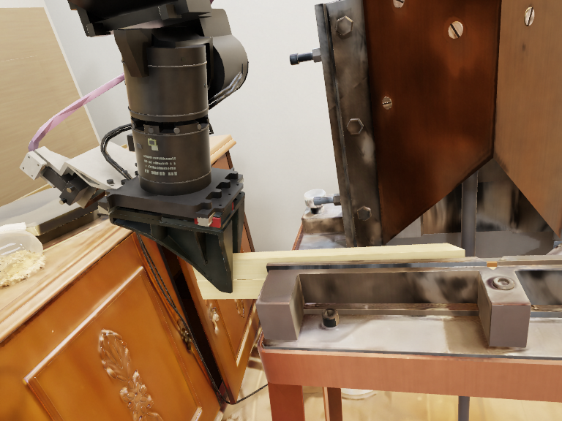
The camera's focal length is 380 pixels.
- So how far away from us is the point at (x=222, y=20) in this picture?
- About 32.8 cm
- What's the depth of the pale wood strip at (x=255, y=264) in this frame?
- About 32.7 cm
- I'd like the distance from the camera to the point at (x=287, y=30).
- About 147.7 cm
